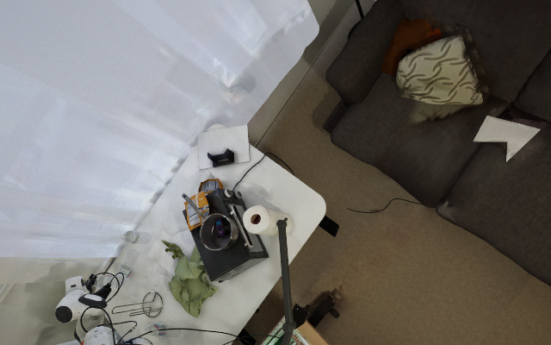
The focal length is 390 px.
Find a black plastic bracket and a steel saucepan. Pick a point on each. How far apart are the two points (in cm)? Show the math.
Black plastic bracket: pixel (226, 155), depth ~ 198.8 cm
Steel saucepan: pixel (208, 232), depth ~ 170.6 cm
Difference in the image plane ~ 34.9 cm
Depth difference = 198.8 - 170.6 = 28.2 cm
Total distance = sqrt(difference in the image plane**2 + depth difference**2) = sqrt(34.9**2 + 28.2**2) = 44.9 cm
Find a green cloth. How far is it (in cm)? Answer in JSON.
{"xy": [188, 285], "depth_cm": 188.2}
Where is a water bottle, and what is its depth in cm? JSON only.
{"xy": [133, 257], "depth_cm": 203.6}
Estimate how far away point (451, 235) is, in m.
2.240
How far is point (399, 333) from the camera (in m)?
2.236
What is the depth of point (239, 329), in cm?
180.5
